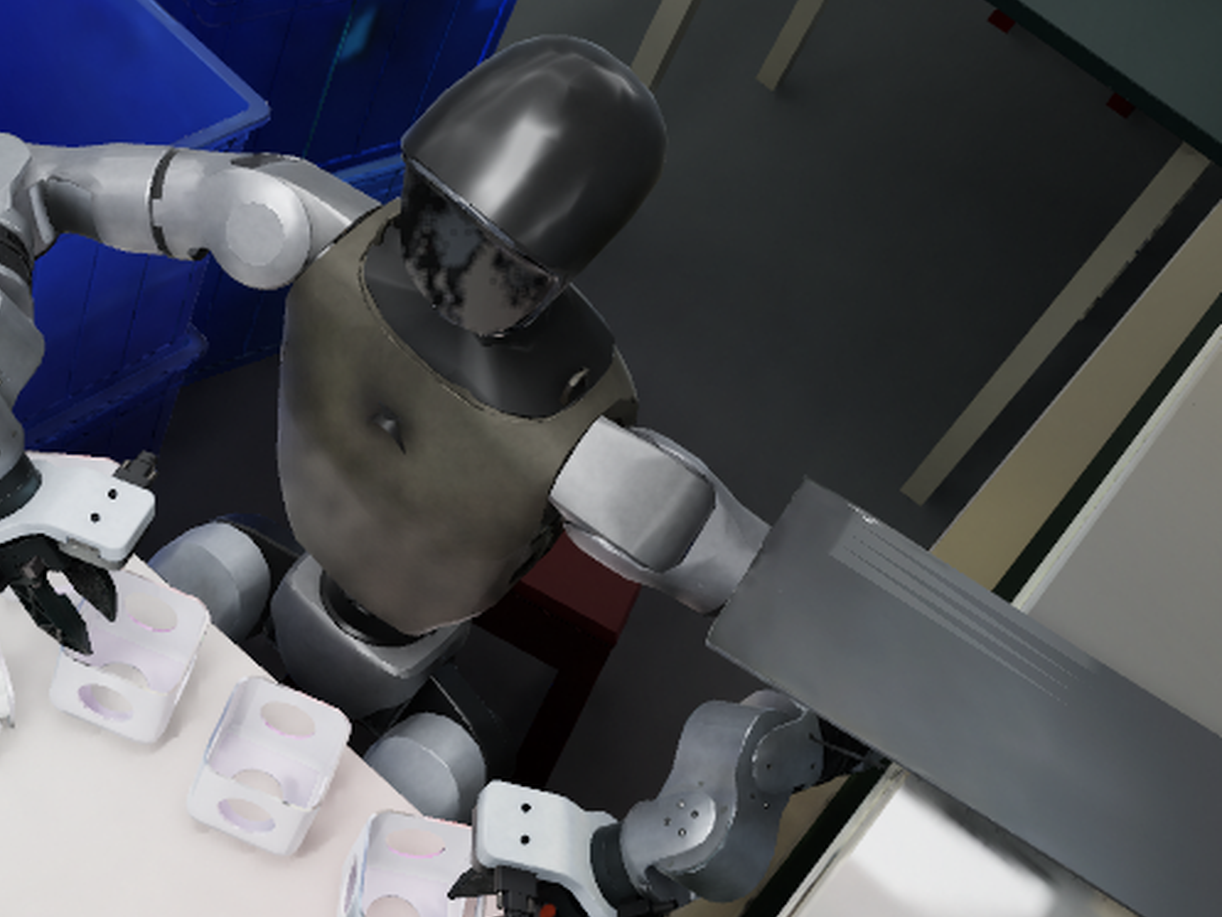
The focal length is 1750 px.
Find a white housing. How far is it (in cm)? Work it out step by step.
Location: (67, 689)
Edges: (97, 727), (157, 583)
Size in pixels = sqrt((157 - 97)^2 + (727 - 583)^2) = 156 px
Real size: about 10.3 cm
Depth = focal length * real size / size in pixels = 1750 * 10.3 / 156 = 115.5 cm
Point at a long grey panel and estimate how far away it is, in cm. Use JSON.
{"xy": [1075, 716], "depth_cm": 86.2}
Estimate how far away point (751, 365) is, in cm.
271.6
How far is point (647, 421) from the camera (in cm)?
257.7
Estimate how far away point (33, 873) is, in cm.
110.1
